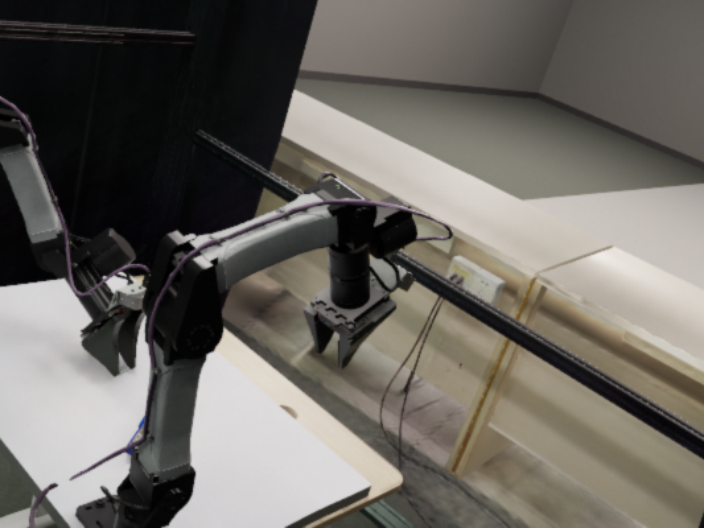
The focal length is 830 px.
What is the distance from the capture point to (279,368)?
2964 millimetres

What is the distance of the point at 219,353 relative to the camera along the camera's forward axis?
5.673 feet

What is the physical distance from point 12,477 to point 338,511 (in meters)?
1.12

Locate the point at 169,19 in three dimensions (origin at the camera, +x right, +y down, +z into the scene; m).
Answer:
(-0.623, -0.837, 2.833)

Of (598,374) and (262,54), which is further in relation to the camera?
(262,54)

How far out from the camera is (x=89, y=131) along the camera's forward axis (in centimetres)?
284.5

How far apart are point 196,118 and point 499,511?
1578mm

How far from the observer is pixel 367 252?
1.12m

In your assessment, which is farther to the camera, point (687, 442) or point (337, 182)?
point (687, 442)

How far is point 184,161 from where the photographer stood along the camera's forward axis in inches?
107.95

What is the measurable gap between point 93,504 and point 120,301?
37.9 cm

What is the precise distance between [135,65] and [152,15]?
18.2cm

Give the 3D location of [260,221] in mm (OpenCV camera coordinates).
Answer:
(-110, -52, 1002)

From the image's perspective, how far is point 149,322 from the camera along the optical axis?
0.99 meters

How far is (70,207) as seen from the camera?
2909 millimetres

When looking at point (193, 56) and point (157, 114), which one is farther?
point (157, 114)

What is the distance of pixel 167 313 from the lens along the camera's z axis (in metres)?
0.98

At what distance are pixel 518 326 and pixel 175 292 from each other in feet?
4.09

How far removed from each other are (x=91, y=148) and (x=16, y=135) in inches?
63.68

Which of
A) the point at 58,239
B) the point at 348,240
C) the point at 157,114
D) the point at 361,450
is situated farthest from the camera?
the point at 157,114

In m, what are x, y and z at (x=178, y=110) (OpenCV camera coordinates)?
(-0.554, -0.493, 2.658)

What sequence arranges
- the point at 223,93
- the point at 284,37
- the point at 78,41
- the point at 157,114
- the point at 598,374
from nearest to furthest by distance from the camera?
the point at 598,374 → the point at 78,41 → the point at 284,37 → the point at 223,93 → the point at 157,114

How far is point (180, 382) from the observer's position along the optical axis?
1019mm
